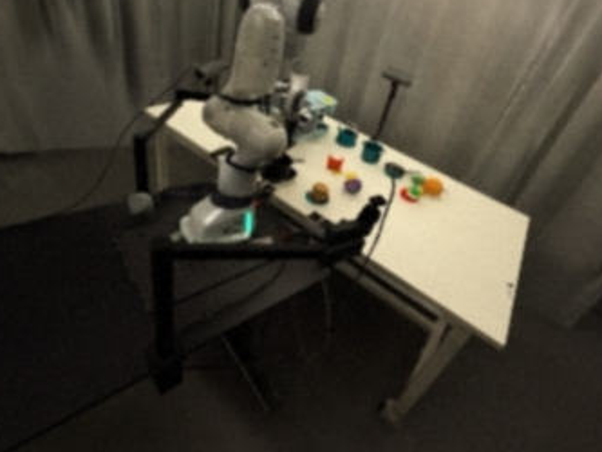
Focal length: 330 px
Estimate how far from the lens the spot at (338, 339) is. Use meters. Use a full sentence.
The z-distance from the camera to the spot at (338, 339) is 1.82 m.

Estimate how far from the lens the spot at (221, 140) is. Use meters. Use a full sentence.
The z-distance from the camera to the spot at (221, 140) is 1.59 m.

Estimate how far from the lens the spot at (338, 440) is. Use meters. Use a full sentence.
The z-distance from the camera to the spot at (338, 440) is 1.49 m.

